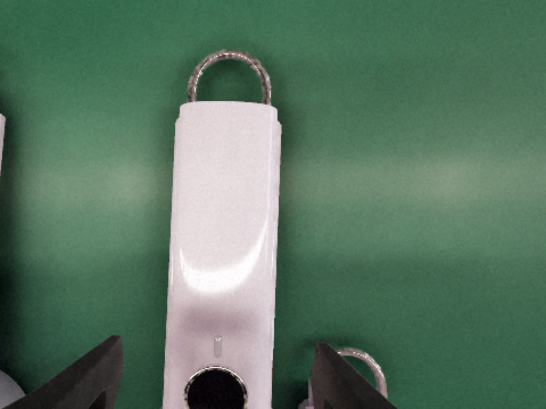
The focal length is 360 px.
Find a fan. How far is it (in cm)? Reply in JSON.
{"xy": [222, 240], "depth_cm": 12.1}
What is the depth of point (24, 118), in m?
0.151
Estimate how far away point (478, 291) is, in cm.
15.2
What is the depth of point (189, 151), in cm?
12.5
